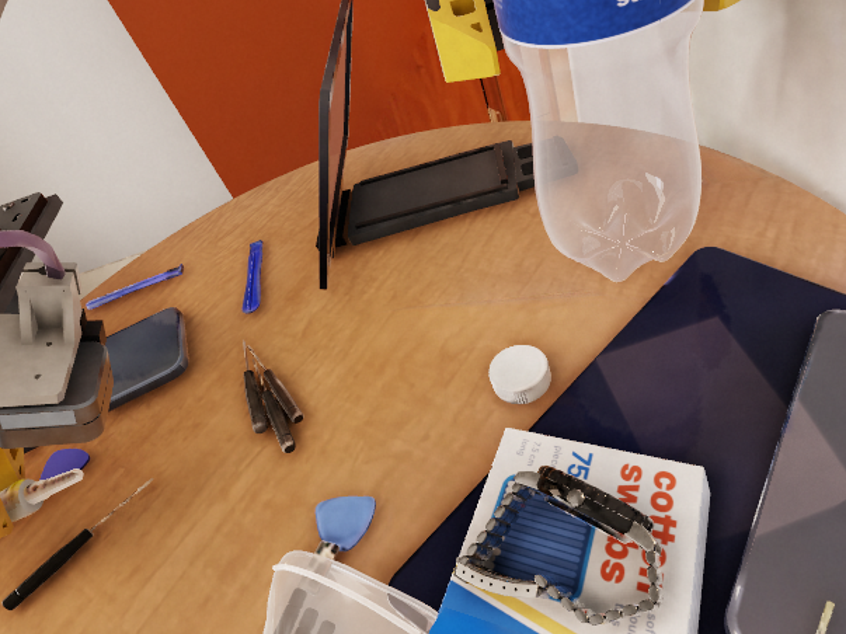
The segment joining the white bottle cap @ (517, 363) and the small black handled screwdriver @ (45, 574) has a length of 25.8cm.
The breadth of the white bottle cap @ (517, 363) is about 3.1cm.
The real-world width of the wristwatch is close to 3.8cm.
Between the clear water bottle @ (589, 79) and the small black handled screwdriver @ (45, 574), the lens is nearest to the clear water bottle.
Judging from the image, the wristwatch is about 5.8cm long.
